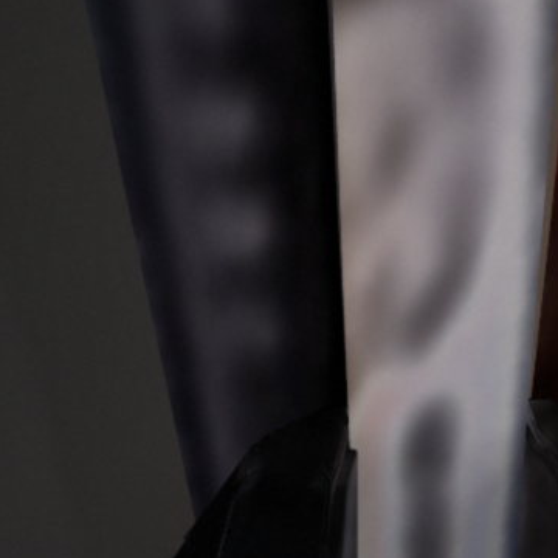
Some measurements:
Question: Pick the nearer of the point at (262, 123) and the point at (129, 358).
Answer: point at (262, 123)

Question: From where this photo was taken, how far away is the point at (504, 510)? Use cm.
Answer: 7.0

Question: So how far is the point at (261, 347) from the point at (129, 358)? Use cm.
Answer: 9.9

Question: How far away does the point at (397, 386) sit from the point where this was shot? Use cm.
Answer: 6.6

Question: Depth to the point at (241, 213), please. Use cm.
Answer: 8.0

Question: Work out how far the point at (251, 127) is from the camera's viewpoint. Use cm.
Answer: 7.6

